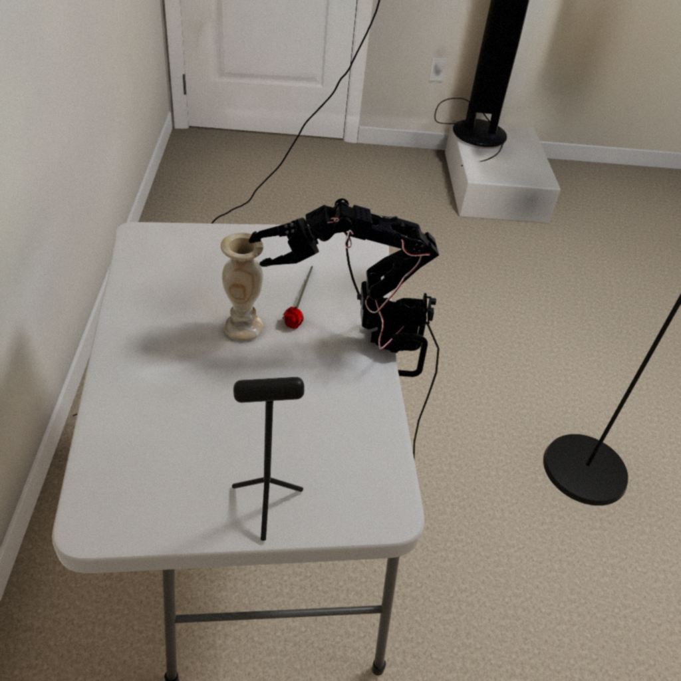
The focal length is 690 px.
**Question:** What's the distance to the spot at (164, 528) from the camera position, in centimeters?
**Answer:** 102 cm

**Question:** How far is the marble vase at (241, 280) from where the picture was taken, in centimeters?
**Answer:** 121 cm

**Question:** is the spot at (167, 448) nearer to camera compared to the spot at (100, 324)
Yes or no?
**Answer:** yes

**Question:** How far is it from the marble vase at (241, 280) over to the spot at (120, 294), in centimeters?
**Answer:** 31 cm

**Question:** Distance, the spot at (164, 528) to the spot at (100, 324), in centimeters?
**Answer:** 47 cm

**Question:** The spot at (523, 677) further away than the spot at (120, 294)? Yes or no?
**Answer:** yes

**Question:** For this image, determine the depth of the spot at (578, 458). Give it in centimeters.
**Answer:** 215 cm

